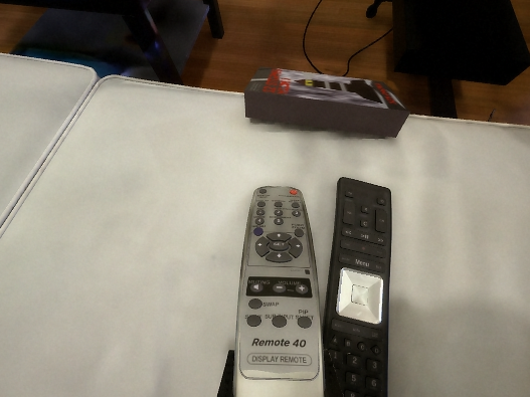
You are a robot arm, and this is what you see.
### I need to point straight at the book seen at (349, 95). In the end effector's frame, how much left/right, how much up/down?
right by 8.1 cm, up by 18.8 cm

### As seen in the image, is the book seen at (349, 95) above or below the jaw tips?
above

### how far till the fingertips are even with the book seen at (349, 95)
13.3 cm

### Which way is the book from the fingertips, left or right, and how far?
right by 8.1 cm

